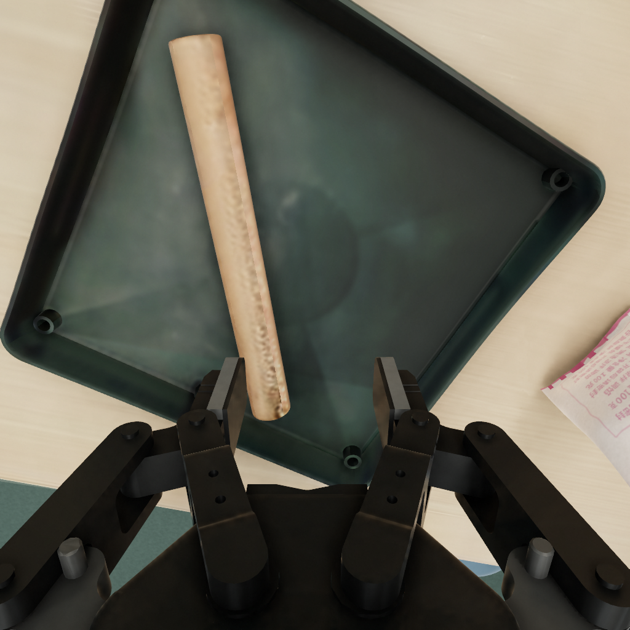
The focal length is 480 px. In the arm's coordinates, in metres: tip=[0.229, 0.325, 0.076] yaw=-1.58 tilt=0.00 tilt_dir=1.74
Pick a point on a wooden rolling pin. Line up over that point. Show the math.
Wooden rolling pin: at (251, 325)
Where the gripper would land: (312, 264)
Error right in the picture ≈ -0.039 m
Error up in the picture ≈ -0.032 m
Picture right, in the arm's axes = (cos(yaw), sin(yaw)) = (cos(-1.58), sin(-1.58)) = (-0.009, -1.000)
Picture up, in the arm's axes = (-sin(yaw), cos(yaw)) = (1.000, -0.009)
Move = error right × picture right + error up × picture up = -0.039 × (-0.009, -1.000) + (-0.032) × (1.000, -0.009) = (-0.032, 0.039) m
New position = tip + move = (0.229, 0.325) + (-0.032, 0.039) = (0.197, 0.364) m
Distance to move = √((-0.032)² + 0.039²) = 0.050 m
Lined up before the move (within 0.02 m)? 0.050 ≥ 0.02, so no
